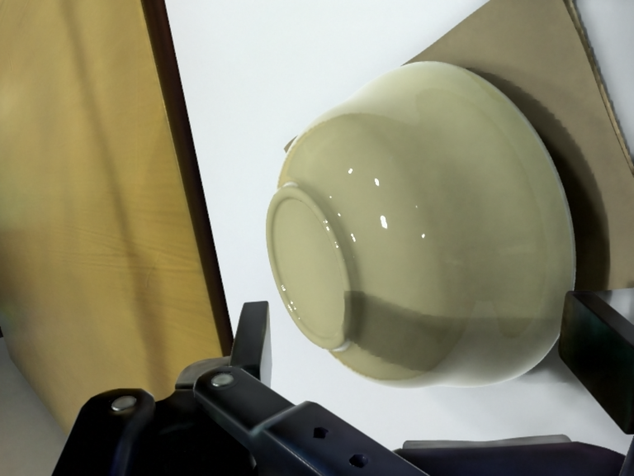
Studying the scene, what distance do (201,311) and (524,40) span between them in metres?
0.371

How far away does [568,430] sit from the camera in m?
0.218

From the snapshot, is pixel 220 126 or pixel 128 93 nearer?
pixel 220 126

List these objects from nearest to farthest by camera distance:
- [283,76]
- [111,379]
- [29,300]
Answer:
[283,76] → [111,379] → [29,300]

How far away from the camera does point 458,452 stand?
0.310ft

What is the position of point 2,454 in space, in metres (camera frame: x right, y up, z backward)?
(-0.813, -0.559, -1.416)

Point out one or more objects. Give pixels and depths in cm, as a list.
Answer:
- cream bowl (413, 254): 16.1 cm

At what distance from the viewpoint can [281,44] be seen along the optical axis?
30.0 centimetres

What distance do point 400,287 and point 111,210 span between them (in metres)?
0.524

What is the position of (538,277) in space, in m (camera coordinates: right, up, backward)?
(0.067, -0.012, -0.166)

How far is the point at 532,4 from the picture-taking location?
0.586 feet

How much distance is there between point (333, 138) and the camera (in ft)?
0.596

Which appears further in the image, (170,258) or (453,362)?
(170,258)

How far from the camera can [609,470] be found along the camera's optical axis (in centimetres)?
9.0

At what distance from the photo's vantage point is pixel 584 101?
0.175 m

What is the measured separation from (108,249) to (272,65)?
0.442m

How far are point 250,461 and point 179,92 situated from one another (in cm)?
38.0

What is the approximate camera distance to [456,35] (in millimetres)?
204
